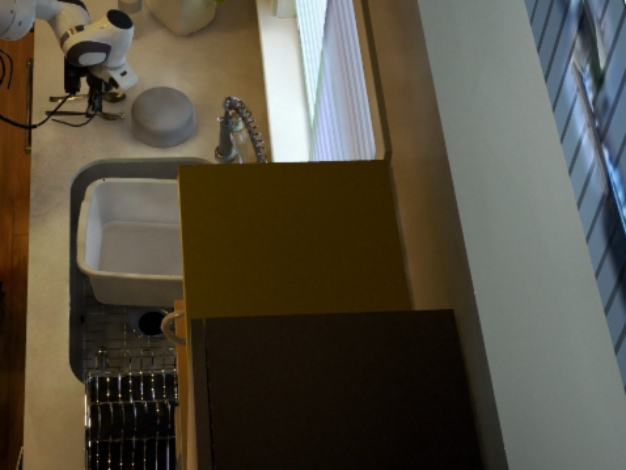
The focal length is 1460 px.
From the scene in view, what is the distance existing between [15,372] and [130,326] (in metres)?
0.84

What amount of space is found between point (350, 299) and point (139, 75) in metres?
2.04

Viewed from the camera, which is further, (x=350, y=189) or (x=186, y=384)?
(x=186, y=384)

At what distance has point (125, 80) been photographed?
364.9 centimetres

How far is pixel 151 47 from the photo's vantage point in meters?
4.02

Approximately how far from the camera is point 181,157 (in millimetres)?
3794

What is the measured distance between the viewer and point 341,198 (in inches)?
85.18

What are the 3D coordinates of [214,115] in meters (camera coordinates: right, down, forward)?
(-0.263, -0.317, 3.888)

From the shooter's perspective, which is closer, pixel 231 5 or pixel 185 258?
pixel 185 258

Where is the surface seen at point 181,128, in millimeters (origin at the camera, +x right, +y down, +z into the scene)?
(-341, -275, 3781)

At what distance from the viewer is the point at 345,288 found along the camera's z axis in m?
2.06

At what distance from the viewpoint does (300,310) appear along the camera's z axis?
203.6 cm

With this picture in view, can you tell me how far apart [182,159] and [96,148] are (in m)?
0.23

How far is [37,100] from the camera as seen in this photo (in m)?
3.87

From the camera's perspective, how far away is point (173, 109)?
379.8 centimetres

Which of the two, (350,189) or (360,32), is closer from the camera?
(350,189)

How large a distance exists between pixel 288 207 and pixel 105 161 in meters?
1.71

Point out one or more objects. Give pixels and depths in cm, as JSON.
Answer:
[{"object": "dish rack", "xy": [143, 406], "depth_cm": 326.8}, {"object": "bowl", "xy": [170, 125], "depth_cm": 376.8}]
